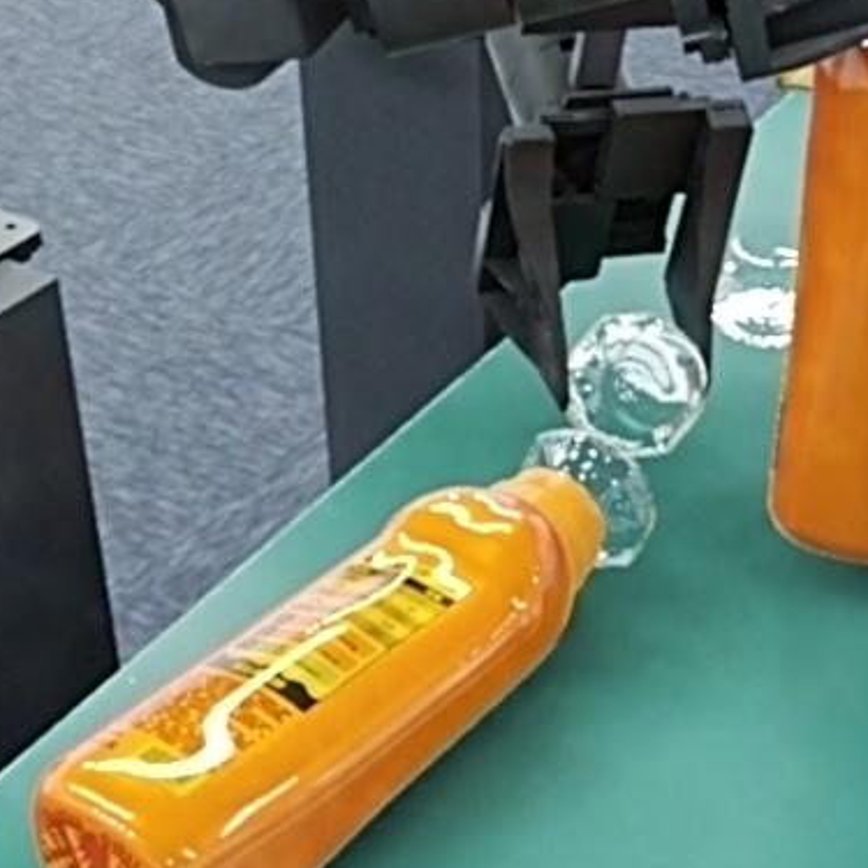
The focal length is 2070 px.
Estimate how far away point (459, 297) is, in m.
1.34
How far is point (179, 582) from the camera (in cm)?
213.0
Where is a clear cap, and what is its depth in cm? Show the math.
Location: (633, 383)
Opposite edges: (636, 312), (636, 455)
Size in the image = 455 − 312 = 143 px
Real size ≈ 6.3 cm
Depth = focal length × real size ÷ size in the image = 2070 × 6.3 ÷ 143 = 91.2 cm
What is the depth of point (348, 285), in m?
1.40
